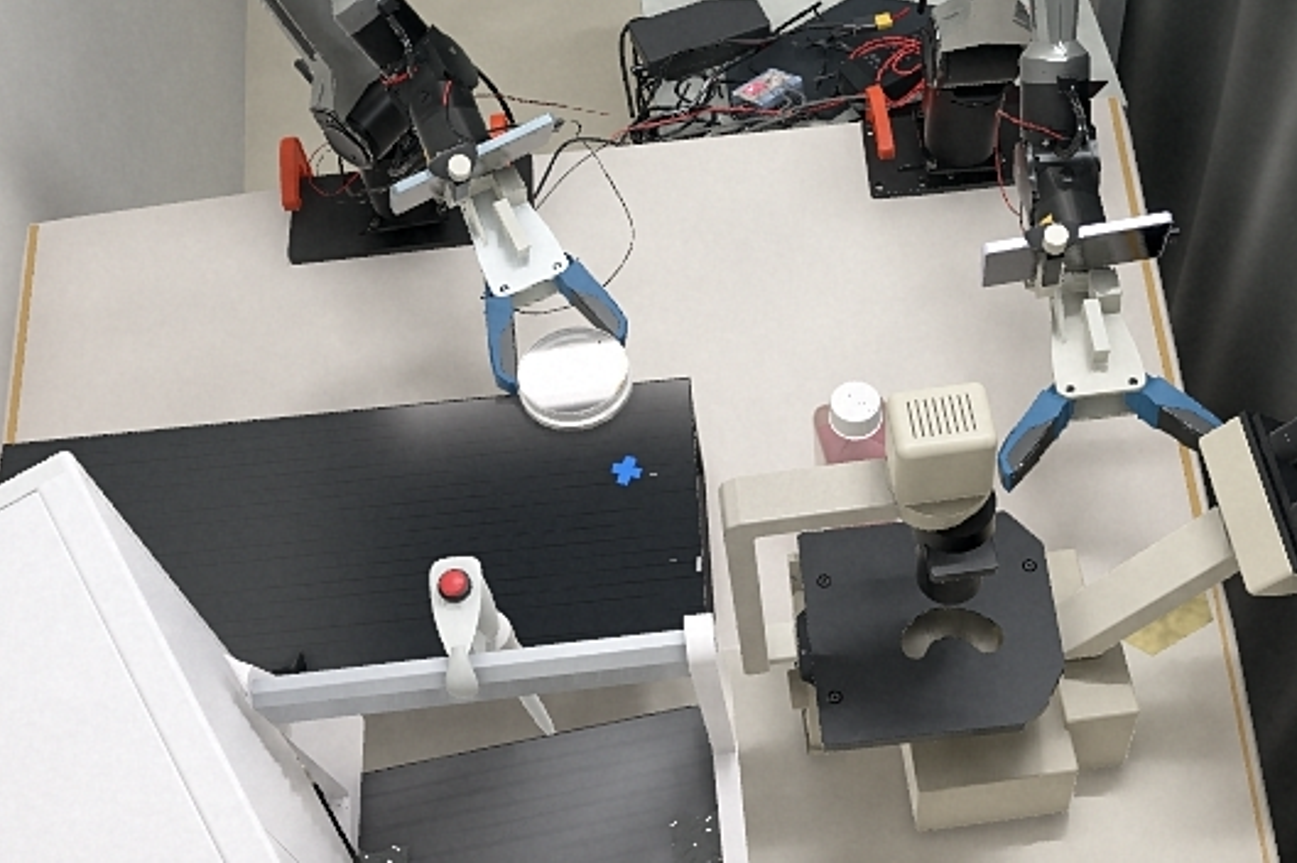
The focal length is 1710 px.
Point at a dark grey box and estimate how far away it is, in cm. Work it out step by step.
Pixel: (729, 15)
Opposite edges: (637, 52), (761, 7)
Span in pixels = sqrt((761 - 637)**2 + (52 - 7)**2) = 132 px
Actual span ~ 14.8 cm
Depth = focal length * actual span / span in pixels = 1710 * 14.8 / 132 = 191.7 cm
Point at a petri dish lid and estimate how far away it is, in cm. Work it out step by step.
Pixel: (584, 388)
Opposite edges: (517, 373), (630, 373)
Span in pixels = 630 - 517 = 113 px
Actual span ~ 9.2 cm
Depth = focal length * actual span / span in pixels = 1710 * 9.2 / 113 = 139.2 cm
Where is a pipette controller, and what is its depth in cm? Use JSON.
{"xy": [469, 626], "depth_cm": 98.3}
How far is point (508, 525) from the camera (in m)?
1.327
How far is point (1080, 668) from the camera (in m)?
1.281
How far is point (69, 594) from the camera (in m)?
0.836
